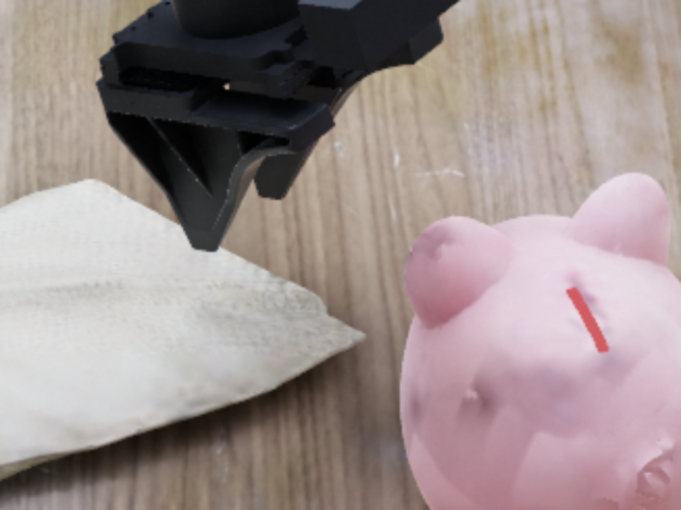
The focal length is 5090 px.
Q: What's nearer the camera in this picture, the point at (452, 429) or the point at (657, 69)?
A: The point at (452, 429).
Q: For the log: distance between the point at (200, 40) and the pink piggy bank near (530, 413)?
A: Roughly 0.19 metres.
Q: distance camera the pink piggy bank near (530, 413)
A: Roughly 1.79 metres.
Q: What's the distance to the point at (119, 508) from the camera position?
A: Roughly 1.89 metres.
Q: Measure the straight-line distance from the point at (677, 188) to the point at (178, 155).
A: Roughly 0.24 metres.
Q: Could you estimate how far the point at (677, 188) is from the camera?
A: Roughly 2.03 metres.
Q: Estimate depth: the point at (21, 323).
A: Roughly 1.93 metres.
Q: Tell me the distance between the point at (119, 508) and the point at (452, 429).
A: Roughly 0.15 metres.
